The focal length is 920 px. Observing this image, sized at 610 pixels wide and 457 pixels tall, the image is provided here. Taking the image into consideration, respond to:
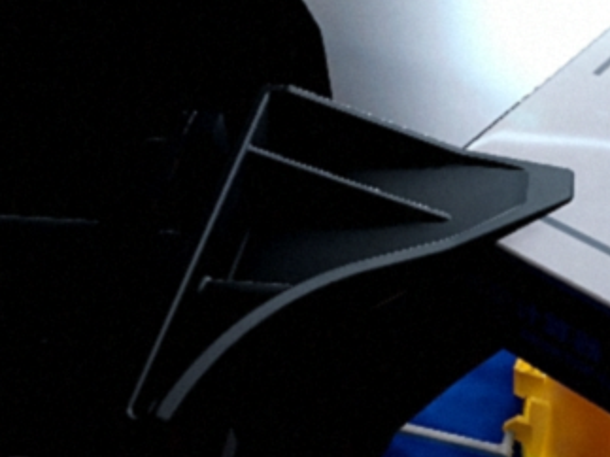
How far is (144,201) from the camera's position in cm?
20.6

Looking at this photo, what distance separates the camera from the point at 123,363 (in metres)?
0.168

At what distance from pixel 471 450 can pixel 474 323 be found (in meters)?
0.156

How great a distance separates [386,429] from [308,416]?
20 millimetres

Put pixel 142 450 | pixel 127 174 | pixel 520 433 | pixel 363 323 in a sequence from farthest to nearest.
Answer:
pixel 520 433, pixel 363 323, pixel 127 174, pixel 142 450

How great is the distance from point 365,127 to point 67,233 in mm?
74

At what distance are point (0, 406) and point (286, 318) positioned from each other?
6.9 centimetres

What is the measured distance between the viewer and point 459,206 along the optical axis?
214 millimetres

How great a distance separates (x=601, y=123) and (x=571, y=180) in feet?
0.082

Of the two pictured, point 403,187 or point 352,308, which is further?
point 403,187

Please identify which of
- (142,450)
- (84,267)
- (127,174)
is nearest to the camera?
(142,450)

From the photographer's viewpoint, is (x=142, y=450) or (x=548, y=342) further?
(x=548, y=342)

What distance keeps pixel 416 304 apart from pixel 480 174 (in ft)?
0.146

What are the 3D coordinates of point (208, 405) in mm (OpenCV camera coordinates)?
(-17, 32, 171)

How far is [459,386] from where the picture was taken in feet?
1.355

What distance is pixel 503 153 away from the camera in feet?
0.753

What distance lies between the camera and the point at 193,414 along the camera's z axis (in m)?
0.166

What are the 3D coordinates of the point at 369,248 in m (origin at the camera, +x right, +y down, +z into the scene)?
(0.014, 0.004, 0.207)

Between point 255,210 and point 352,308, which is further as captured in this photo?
point 255,210

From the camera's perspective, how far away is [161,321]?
17.4 centimetres

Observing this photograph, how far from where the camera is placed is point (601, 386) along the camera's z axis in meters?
0.208

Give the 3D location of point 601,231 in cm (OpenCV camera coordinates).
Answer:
(6.8, 0.1, 20.6)

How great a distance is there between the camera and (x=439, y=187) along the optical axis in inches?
8.62
